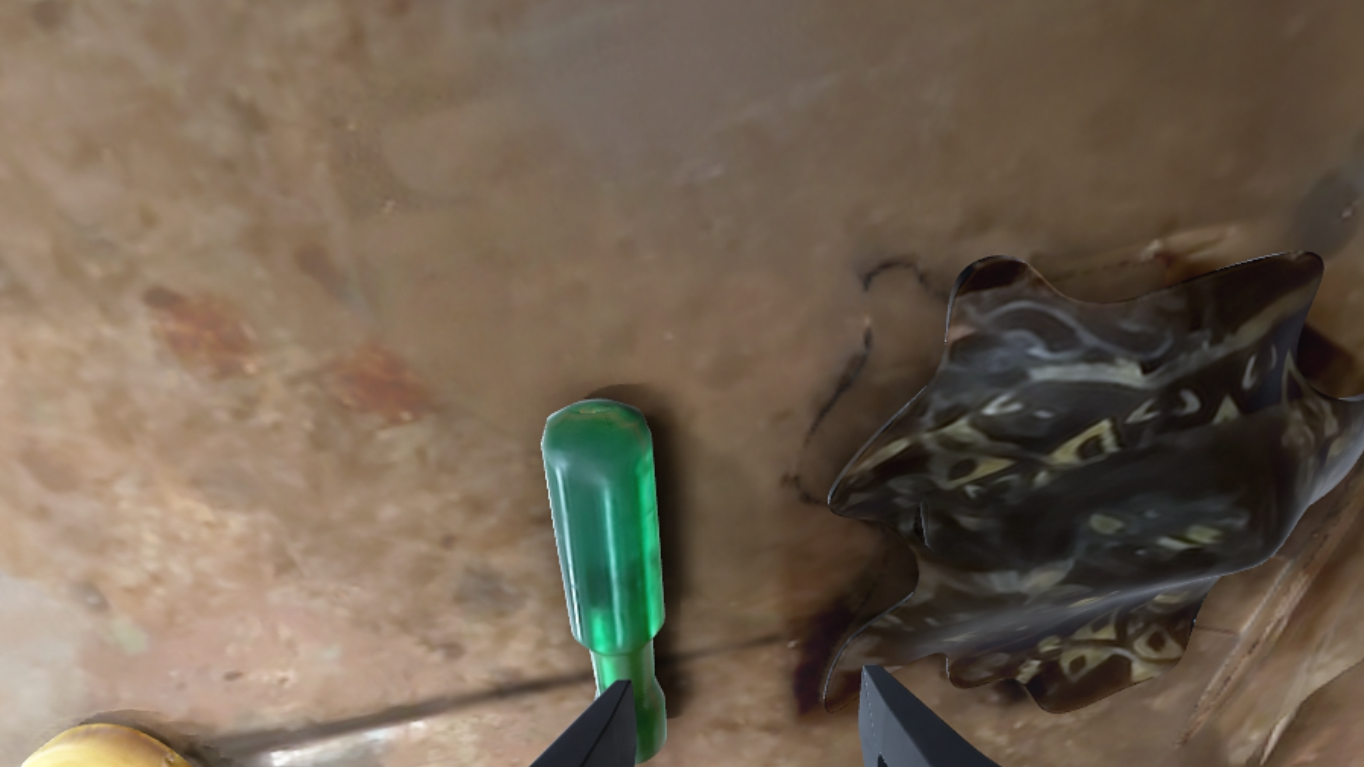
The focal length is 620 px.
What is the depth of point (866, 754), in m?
0.106
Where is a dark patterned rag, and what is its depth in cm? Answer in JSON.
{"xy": [1021, 526], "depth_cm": 12.9}
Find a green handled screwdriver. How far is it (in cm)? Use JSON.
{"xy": [625, 535], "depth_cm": 13.4}
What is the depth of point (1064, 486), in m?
0.120
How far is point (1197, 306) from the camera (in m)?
0.100
